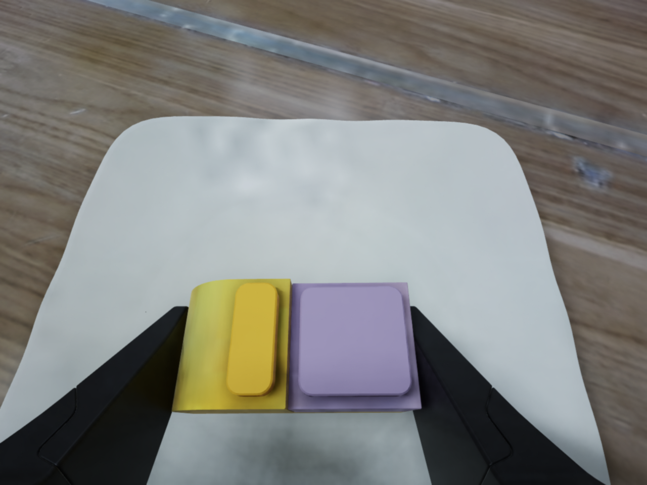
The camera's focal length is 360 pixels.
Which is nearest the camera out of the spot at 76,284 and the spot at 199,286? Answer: the spot at 199,286
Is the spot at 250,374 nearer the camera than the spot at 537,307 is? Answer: yes
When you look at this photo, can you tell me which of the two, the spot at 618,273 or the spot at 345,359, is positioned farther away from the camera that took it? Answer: the spot at 618,273
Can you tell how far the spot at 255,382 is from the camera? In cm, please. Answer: about 8.2 cm
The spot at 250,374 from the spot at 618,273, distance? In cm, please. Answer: about 18.5 cm
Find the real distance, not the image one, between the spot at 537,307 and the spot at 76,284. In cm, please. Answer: about 19.3 cm
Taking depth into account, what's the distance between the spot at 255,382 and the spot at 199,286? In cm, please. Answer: about 3.3 cm
